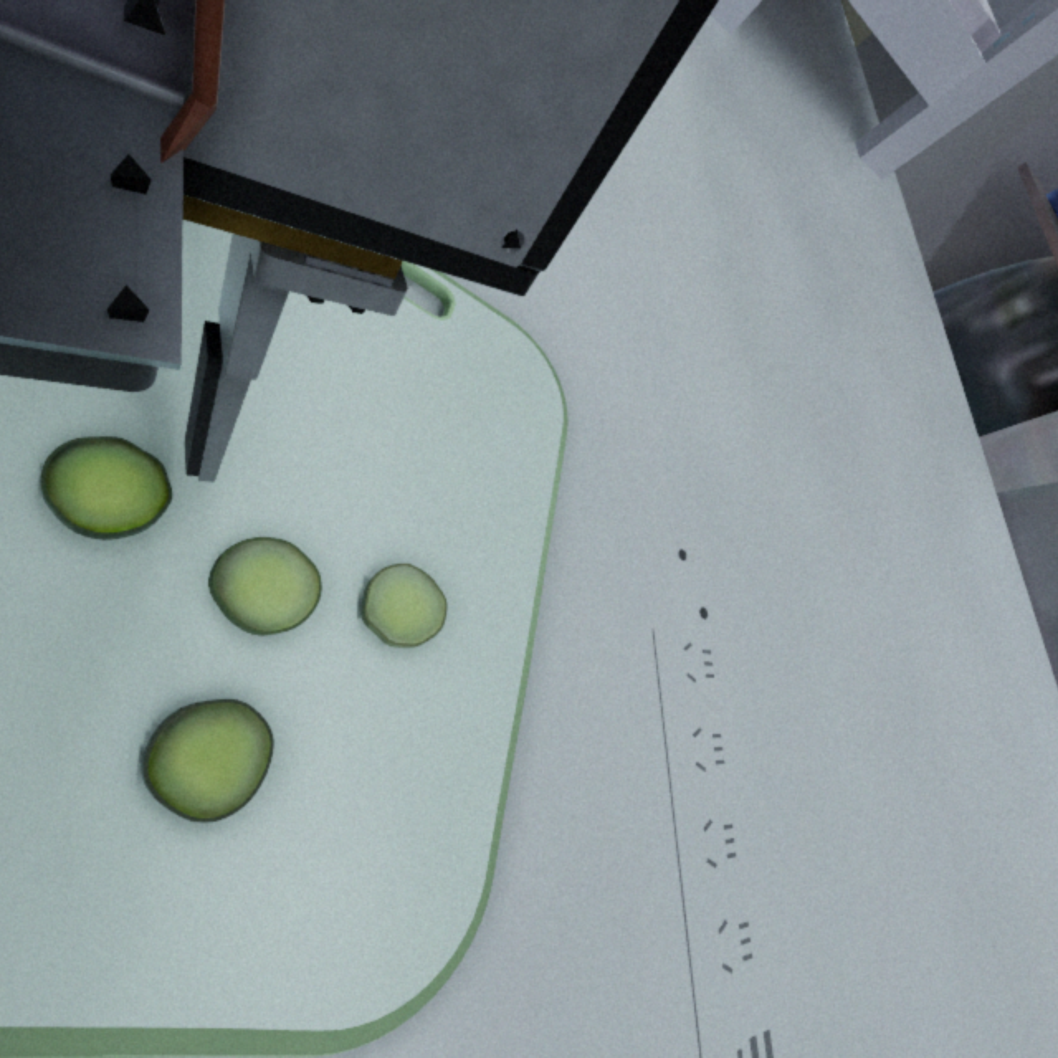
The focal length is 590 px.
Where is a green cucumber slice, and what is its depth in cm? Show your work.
Pixel: (81, 470)
Edges: (106, 436), (106, 540)
Apparent size = 540 - 436 = 104 px
Actual size ≈ 3.2 cm
Distance = focal length * actual size / apparent size = 590 * 3.2 / 104 = 18.2 cm
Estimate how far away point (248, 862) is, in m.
0.169
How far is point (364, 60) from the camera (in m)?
0.077
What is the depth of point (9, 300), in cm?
6.1
